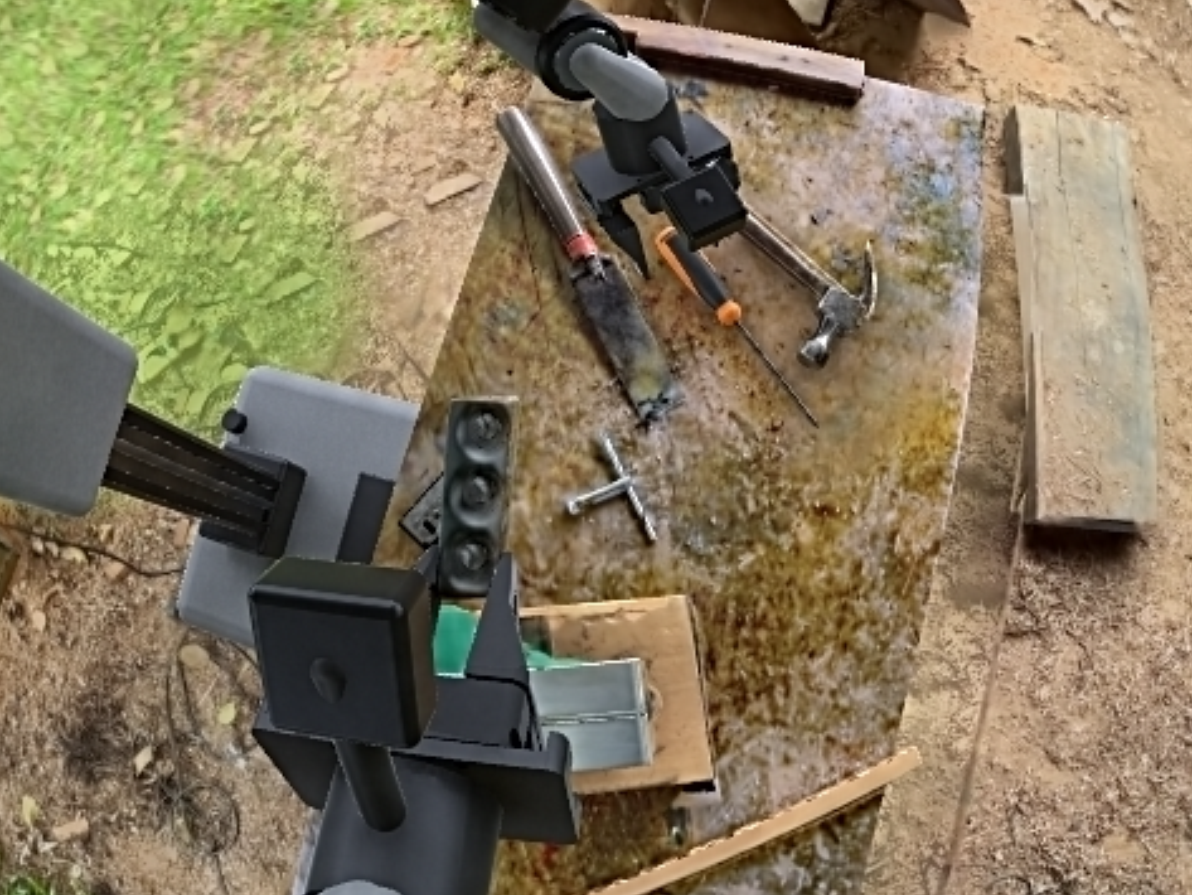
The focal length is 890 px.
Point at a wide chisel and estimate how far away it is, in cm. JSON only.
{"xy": [621, 308], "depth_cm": 81.2}
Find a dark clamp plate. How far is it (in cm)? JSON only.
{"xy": [482, 508], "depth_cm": 33.1}
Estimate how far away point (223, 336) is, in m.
1.621
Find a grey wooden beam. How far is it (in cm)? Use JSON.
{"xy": [1097, 220], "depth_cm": 163.0}
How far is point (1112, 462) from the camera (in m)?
1.499
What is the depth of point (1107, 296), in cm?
158.7
